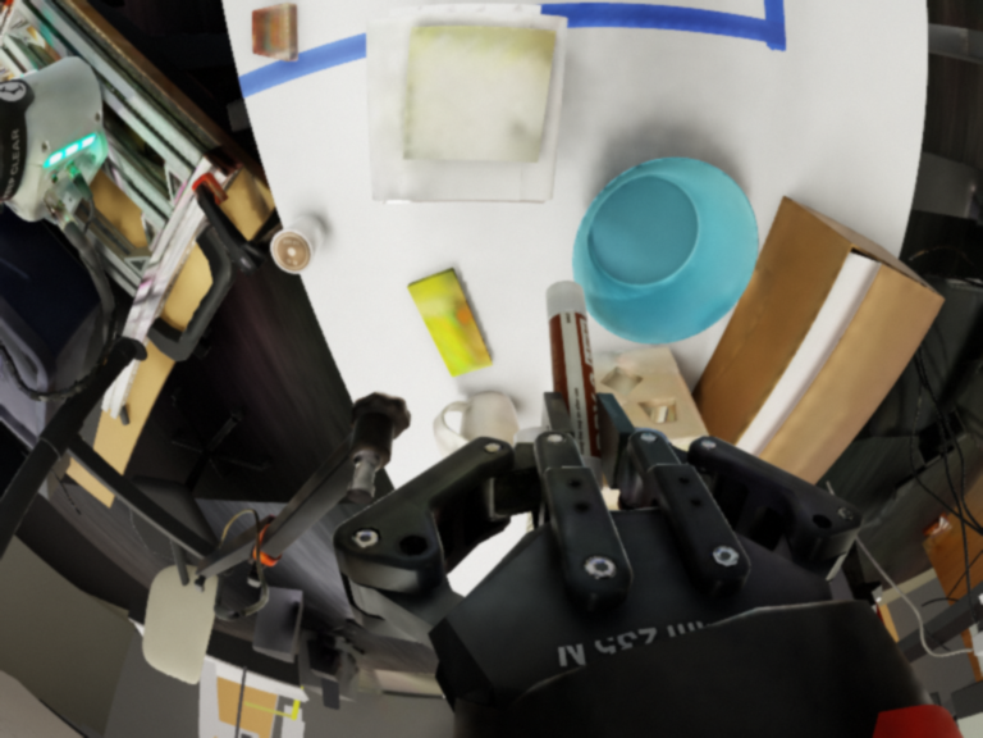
Can you tell me how I should move the hand, sideways, vertically and forward or back, to get to the small white cup at column 293, row 259?

left 22 centimeters, then up 5 centimeters, then forward 23 centimeters

Can you tell me how I should move the hand, sideways, vertically and forward or back, to get to the small brown block at column 275, row 32?

left 22 centimeters, then up 26 centimeters, then forward 18 centimeters

Can you tell me how I should move the hand, sideways, vertically and forward or back, to get to the blue bowl at column 681, row 223?

right 15 centimeters, then up 8 centimeters, then forward 26 centimeters

Question for the scene: gripper goes 60 centimeters ahead in its facing direction — is the yellow block at column 429, row 299 still beyond it? (yes/no)

no

Align with the yellow block at column 429, row 299: left or right?

left

